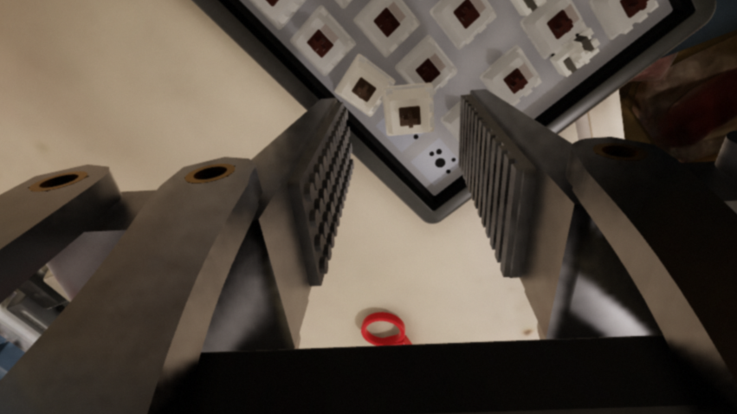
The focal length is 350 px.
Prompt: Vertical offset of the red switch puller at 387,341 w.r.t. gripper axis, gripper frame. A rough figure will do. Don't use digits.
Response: fourteen centimetres down

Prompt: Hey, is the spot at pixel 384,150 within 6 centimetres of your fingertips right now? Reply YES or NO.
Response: YES

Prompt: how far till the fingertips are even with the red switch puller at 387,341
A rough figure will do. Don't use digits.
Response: four centimetres

